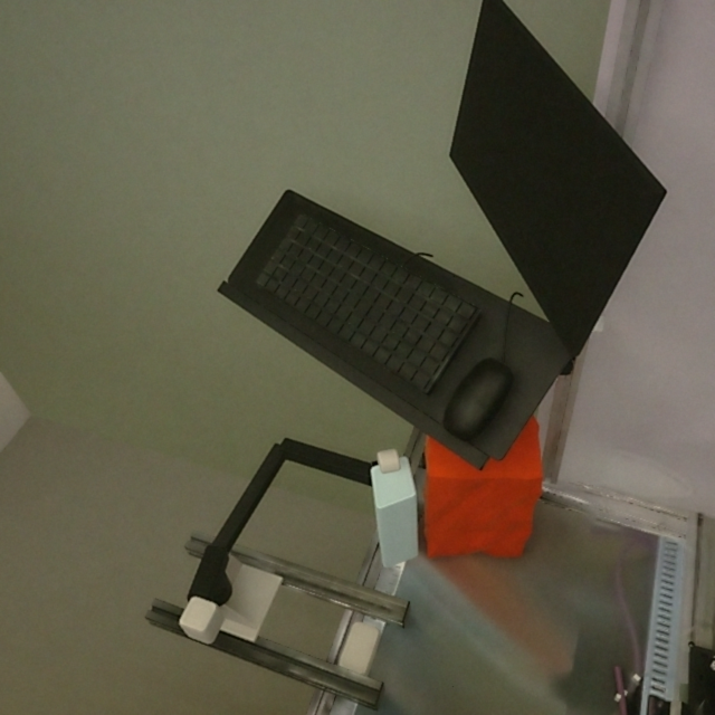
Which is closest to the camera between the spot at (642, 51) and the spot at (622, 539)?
spot at (642, 51)
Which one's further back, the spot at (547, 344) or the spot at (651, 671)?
spot at (651, 671)
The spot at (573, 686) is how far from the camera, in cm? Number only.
92.2
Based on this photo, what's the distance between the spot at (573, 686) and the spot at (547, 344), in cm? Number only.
47.7
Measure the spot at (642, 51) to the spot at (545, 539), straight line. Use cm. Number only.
72.2
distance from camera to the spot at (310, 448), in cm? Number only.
100.6
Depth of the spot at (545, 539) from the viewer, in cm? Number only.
106.4
